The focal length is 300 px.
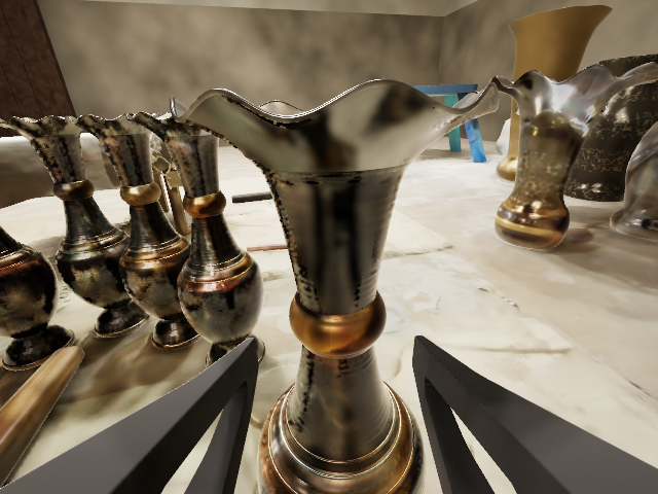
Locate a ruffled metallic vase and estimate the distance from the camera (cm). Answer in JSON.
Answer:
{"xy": [560, 105], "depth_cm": 57.3}

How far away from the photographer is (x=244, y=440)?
0.318 feet

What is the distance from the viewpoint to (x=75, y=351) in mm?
393

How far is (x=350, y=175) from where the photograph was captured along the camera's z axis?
0.085 m

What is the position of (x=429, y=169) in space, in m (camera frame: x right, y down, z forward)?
(0.548, -0.425, 1.644)

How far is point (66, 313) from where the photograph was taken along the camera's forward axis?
514mm

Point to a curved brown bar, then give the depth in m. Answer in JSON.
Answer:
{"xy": [23, 419], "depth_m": 0.300}

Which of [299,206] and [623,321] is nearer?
[299,206]

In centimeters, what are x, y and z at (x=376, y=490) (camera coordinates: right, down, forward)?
(2.1, 10.9, 13.5)

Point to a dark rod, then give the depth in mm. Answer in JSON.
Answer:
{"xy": [236, 199], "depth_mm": 1092}

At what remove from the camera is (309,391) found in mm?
137

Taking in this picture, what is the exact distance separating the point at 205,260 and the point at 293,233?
0.246 metres

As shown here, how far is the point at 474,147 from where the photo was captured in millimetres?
1761

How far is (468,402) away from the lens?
0.069 metres

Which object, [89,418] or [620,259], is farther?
[620,259]

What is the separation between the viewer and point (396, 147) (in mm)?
78

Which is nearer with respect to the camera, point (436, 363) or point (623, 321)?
point (436, 363)

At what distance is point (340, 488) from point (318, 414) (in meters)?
0.033

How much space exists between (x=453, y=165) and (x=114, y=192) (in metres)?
1.746

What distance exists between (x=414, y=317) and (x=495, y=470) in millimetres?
222
